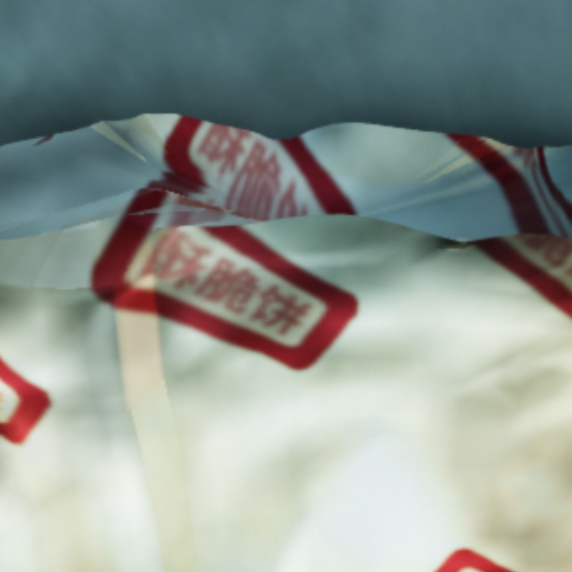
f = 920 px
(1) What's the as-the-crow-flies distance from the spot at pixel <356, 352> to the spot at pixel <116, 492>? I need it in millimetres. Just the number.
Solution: 22
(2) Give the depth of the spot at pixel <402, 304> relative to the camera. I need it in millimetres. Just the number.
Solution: 71
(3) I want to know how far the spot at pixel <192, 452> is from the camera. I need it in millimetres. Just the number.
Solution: 76
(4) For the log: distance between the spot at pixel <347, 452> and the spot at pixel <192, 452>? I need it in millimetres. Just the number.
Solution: 13
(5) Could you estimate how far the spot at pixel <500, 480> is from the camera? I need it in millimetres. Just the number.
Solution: 76
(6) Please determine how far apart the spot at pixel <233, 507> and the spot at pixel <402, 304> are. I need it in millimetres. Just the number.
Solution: 24
